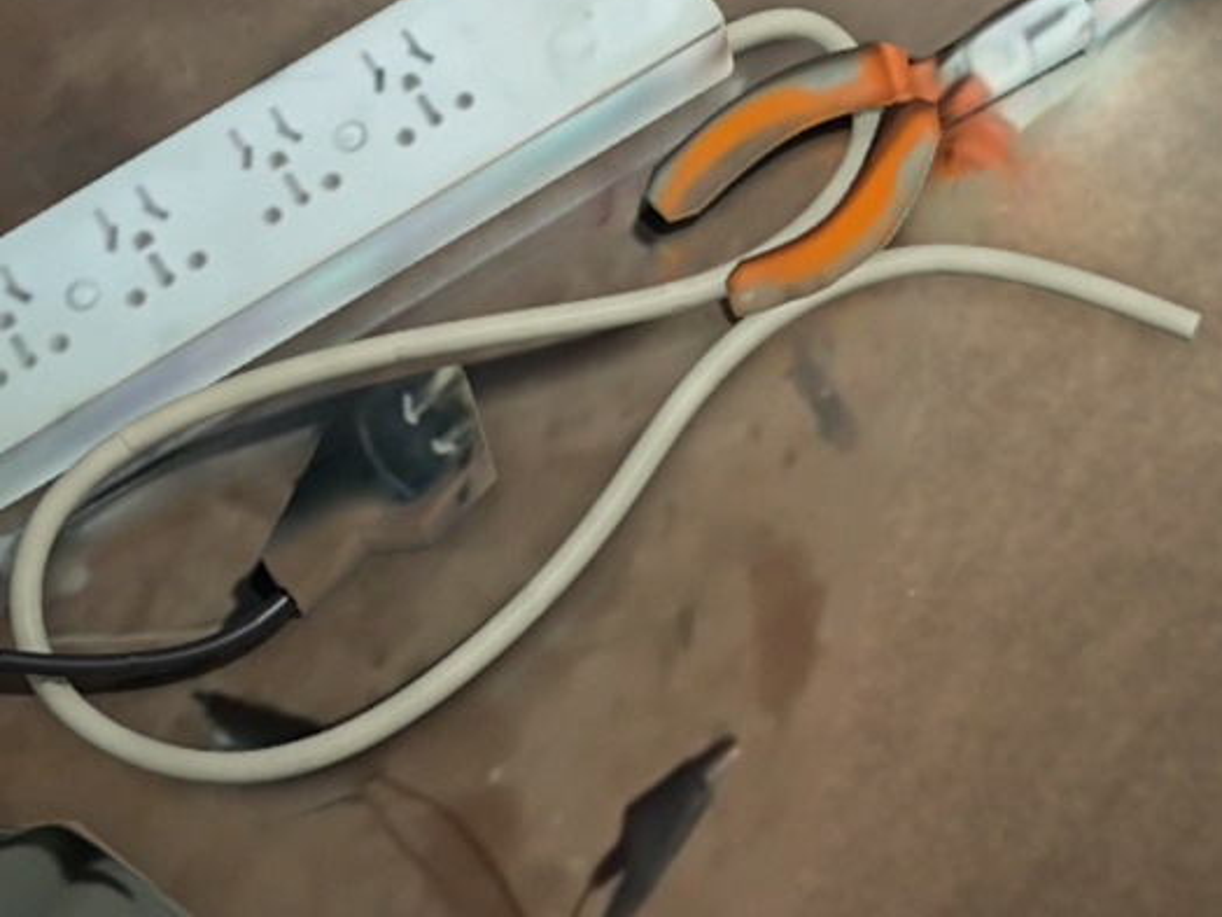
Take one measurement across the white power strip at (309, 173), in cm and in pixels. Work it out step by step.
Actual size ≈ 6.7 cm
Opposite edges: (256, 84), (375, 284)
Apparent size = √((375 − 256)² + (284 − 84)²) = 233 px
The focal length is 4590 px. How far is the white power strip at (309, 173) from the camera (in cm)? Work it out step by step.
Depth = focal length × actual size ÷ apparent size = 4590 × 6.7 ÷ 233 = 132.0 cm
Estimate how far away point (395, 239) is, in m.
1.302
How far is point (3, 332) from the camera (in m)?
1.285
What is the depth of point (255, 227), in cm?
129.5
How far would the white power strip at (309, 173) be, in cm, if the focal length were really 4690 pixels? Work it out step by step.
Depth = focal length × actual size ÷ apparent size = 4690 × 6.7 ÷ 233 = 134.9 cm
